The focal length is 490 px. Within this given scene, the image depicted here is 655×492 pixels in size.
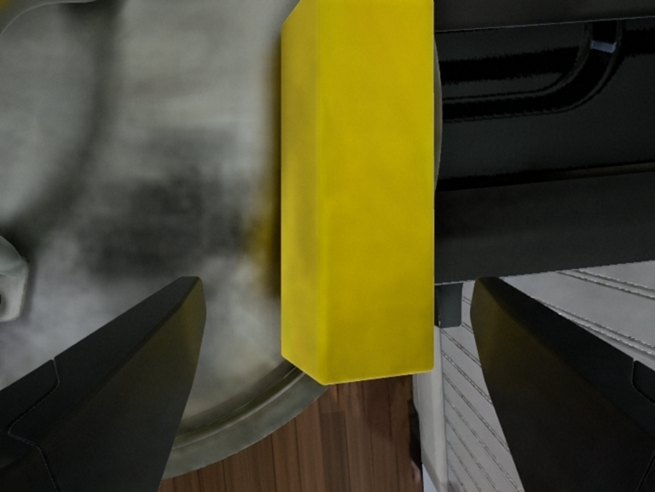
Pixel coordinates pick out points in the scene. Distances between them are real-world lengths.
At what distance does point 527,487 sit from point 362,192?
0.196 feet

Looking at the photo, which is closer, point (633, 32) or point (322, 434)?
point (633, 32)

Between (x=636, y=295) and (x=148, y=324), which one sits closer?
(x=148, y=324)

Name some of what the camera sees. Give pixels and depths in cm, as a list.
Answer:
- yellow block [333,126]: 9.7 cm

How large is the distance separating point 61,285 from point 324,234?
7.0cm

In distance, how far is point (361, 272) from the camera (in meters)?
0.100

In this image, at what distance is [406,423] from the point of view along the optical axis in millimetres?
1141

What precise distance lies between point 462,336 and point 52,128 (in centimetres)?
77.3

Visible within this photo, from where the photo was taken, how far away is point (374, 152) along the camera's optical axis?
101 millimetres

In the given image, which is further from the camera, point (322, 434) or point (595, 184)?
point (322, 434)

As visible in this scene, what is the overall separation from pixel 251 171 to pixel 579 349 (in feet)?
0.272

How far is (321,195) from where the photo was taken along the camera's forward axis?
97mm

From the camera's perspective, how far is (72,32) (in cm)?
11.3

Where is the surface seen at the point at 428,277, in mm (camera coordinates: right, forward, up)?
(22, 106, -7)

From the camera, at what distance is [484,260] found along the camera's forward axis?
0.147m

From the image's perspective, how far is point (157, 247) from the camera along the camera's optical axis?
121 mm

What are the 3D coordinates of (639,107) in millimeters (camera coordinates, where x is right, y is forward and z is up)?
(109, 172, 49)

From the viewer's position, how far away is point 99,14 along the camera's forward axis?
113mm
